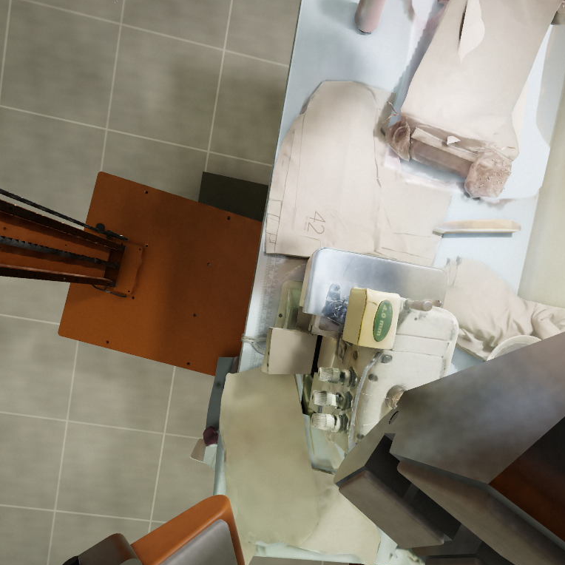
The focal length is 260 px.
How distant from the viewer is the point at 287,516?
0.435 m

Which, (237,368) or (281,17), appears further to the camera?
(281,17)

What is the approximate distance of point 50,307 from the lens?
1212 millimetres

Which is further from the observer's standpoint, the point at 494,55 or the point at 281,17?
the point at 281,17

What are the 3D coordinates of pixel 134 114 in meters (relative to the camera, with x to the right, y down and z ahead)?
(-0.652, -0.712, 1.308)

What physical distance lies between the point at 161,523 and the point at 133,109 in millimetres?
1959

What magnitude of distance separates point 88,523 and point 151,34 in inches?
90.12

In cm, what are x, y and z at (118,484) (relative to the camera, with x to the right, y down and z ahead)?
(-79.3, 99.9, 114.0)

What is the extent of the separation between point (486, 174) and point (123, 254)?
96.8 centimetres

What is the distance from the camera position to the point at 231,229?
955mm

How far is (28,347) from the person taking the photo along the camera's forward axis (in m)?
1.191

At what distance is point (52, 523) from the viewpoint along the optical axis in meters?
1.111

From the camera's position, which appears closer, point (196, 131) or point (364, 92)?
point (364, 92)

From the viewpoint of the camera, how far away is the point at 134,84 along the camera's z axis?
4.333 feet

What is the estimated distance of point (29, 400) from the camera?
116.7 centimetres

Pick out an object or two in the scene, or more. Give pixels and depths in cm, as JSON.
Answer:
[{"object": "plain beige fabric panel", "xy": [270, 470], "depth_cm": 44.3}]

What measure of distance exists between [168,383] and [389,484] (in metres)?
1.345

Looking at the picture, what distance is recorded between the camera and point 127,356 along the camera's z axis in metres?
1.202
